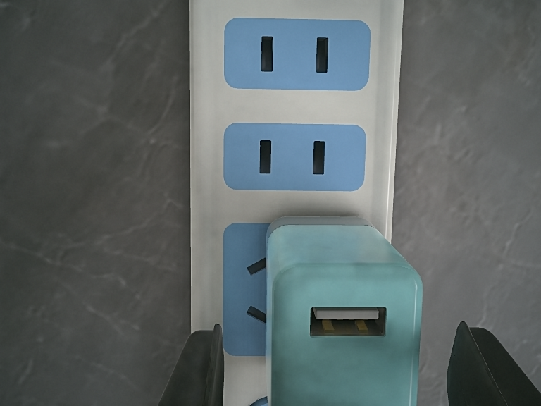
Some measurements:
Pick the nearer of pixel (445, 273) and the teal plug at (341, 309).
teal plug at (341, 309)
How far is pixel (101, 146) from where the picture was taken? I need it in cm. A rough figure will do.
17
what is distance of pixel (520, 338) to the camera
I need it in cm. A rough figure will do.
19
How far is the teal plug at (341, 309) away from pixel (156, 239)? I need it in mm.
85
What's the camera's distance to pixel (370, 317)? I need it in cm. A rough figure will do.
11
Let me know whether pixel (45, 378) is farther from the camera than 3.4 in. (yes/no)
yes
